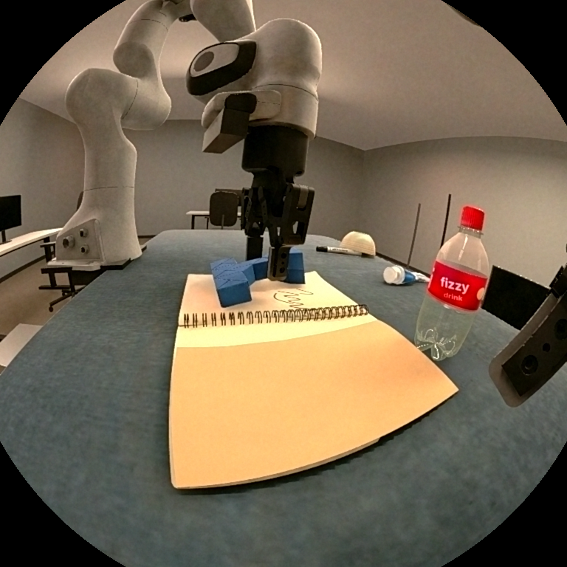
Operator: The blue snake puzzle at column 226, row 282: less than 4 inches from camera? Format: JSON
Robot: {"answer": false}
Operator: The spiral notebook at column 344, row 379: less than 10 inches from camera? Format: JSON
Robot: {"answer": true}
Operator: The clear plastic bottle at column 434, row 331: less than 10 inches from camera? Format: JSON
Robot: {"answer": true}
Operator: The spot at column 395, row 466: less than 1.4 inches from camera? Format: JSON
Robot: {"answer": false}
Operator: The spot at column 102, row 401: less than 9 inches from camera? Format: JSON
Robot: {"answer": true}
